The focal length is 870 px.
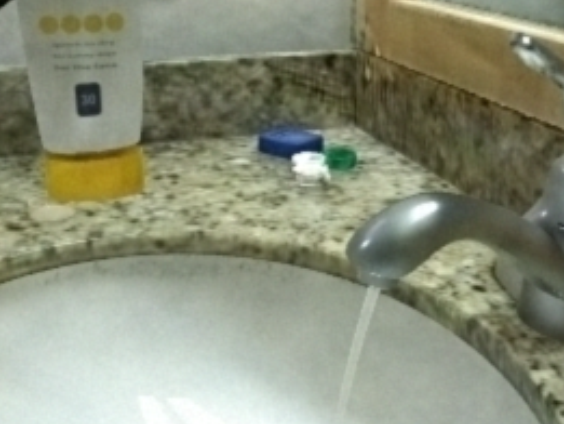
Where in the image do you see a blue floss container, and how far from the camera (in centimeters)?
(314, 143), 77.9 centimeters

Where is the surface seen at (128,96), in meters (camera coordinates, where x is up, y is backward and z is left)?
(0.053, -0.401, 0.070)

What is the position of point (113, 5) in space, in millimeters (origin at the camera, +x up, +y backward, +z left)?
(92, -387, 75)

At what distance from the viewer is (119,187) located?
0.41 m

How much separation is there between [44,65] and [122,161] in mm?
55

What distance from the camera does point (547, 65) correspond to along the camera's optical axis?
1.307 ft

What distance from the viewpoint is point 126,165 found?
409mm

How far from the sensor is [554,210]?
448mm

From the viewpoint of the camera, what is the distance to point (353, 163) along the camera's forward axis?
0.75 m

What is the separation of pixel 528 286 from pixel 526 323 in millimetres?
21

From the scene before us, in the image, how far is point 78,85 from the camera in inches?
15.38

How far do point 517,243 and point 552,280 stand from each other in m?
0.03

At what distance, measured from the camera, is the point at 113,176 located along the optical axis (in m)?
0.41

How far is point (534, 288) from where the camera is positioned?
0.47 meters
